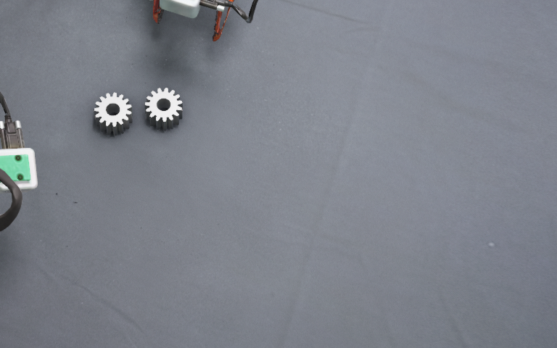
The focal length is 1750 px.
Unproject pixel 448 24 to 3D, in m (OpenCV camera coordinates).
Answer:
(0.198, -0.174, 2.030)

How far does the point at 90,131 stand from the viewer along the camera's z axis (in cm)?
195.9

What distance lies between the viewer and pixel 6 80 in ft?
6.49

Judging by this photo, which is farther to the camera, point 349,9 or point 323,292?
point 349,9

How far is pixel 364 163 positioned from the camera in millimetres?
1958

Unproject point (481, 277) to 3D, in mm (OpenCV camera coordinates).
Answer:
(222, 113, 1912)

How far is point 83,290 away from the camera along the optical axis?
1.89 meters

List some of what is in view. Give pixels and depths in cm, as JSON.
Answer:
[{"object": "silver gear", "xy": [101, 107], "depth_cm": 194.3}]

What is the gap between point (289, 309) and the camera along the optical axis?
1.89m

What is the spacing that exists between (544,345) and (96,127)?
0.55 meters

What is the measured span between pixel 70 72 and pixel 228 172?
217 mm

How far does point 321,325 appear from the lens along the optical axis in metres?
1.88

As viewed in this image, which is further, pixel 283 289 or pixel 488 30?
pixel 488 30

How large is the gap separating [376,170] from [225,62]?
21.5 centimetres

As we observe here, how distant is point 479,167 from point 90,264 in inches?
17.65

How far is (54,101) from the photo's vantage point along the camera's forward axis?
197.2 cm

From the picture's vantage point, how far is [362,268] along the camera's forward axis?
1.91 m
